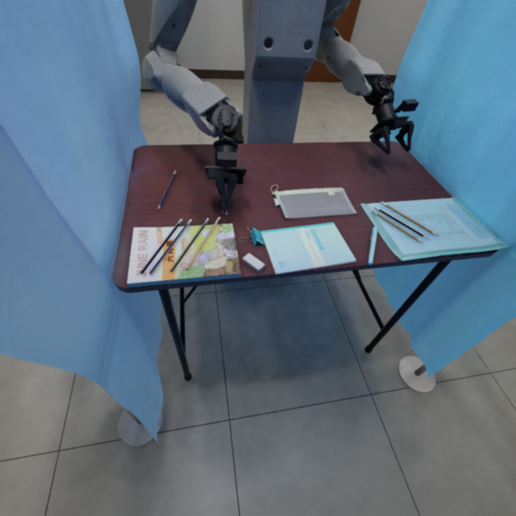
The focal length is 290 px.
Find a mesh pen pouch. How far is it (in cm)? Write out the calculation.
Position in the image: (314, 201)
Opposite edges: (274, 201), (351, 204)
Size in the image = sqrt((351 - 274)**2 + (204 - 201)**2) = 77 px
True size ~ 23.0 cm
Depth = focal length * true size / size in the image = 290 * 23.0 / 77 = 86.6 cm
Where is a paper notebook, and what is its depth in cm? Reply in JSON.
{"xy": [327, 242], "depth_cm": 76.1}
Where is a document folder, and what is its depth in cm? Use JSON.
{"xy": [469, 238], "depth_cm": 81.8}
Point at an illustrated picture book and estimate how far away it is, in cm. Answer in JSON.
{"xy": [148, 241], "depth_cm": 69.5}
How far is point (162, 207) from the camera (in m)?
0.80
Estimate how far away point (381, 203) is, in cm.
88.9
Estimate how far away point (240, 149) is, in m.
1.04
